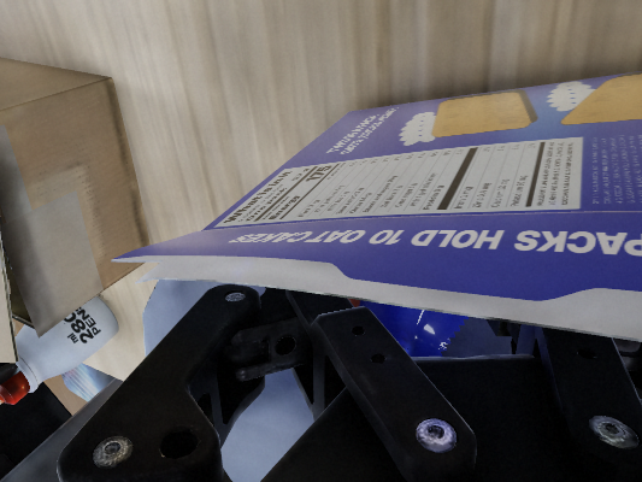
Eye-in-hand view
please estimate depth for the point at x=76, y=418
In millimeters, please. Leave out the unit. 719
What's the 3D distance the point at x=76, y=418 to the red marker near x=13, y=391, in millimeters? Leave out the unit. 316
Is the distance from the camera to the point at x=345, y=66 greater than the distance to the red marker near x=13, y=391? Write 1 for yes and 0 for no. 0
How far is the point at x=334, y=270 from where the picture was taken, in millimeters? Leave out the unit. 97
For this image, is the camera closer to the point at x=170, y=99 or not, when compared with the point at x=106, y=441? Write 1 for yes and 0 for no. 0
